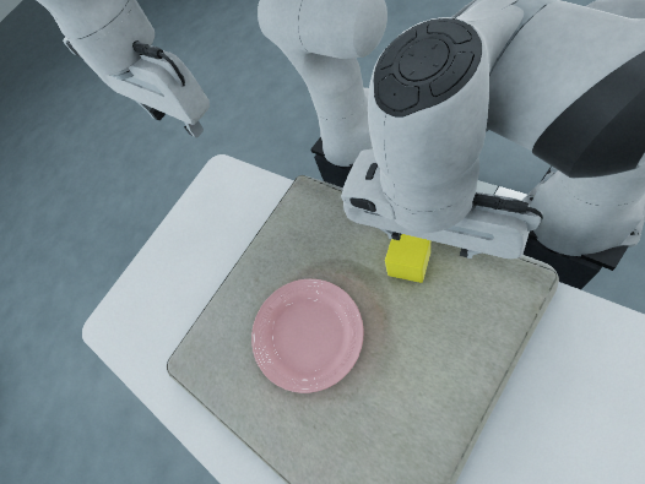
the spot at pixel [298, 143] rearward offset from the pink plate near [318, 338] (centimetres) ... 130
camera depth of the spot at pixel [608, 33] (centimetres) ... 28
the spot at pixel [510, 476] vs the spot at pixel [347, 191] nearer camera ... spot at pixel [347, 191]
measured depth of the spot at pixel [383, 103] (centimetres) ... 28
